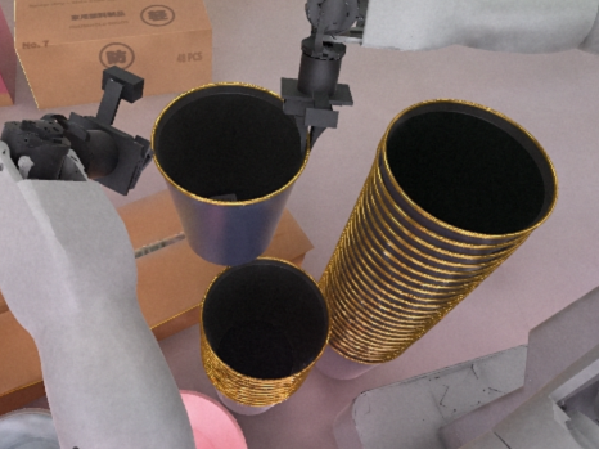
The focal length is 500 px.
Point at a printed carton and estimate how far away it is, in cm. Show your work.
Pixel: (160, 50)
Endpoints: (16, 52), (211, 37)
Span in the image = √((211 − 16)² + (52 − 37)²) = 196 px
True span ≈ 62.4 cm
Depth = focal length × true span / span in the image = 500 × 62.4 / 196 = 159.2 cm
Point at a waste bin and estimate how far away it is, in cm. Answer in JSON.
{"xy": [277, 332], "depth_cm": 119.0}
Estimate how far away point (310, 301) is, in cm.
101.1
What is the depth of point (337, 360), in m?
1.18
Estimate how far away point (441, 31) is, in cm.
62.6
